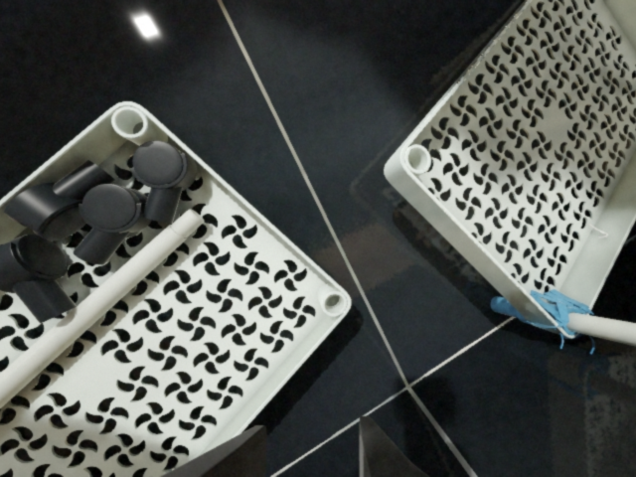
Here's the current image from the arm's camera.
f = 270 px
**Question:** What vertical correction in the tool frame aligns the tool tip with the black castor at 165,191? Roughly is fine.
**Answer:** 9 cm up.

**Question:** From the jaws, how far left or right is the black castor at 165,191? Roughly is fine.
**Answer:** 11 cm left.

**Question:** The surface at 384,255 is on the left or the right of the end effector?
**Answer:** Right.

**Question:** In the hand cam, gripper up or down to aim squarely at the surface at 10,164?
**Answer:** Up.

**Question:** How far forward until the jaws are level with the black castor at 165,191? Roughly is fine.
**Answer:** 10 cm.

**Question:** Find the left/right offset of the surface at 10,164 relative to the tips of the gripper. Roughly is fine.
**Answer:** 22 cm left.

